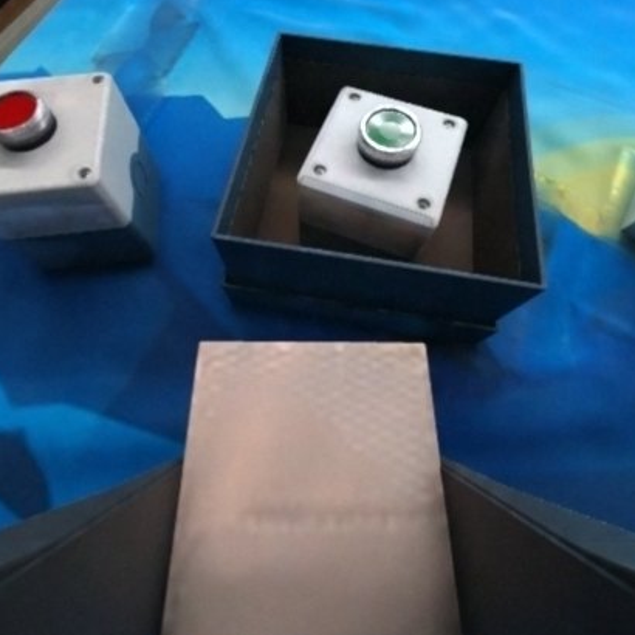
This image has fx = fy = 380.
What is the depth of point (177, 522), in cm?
8.1
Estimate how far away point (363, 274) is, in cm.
17.6
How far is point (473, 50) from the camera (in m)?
0.336
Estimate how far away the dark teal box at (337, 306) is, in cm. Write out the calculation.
True size ~ 15.0 cm
Edge pixels: (219, 284), (489, 336)
Apparent size = sqrt((489 - 219)**2 + (336 - 284)**2) = 275 px
Distance = focal length * true size / apparent size = 380 * 15.0 / 275 = 20.7 cm
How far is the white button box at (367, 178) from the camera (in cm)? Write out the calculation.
True size ~ 6.8 cm
Edge pixels: (305, 161), (444, 200)
Apparent size = sqrt((444 - 305)**2 + (200 - 161)**2) = 144 px
Distance = focal length * true size / apparent size = 380 * 6.8 / 144 = 17.9 cm
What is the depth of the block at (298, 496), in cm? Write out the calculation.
True size ~ 5.8 cm
Edge pixels: (178, 496), (444, 496)
Apparent size = 444 - 178 = 266 px
Distance = focal length * true size / apparent size = 380 * 5.8 / 266 = 8.3 cm
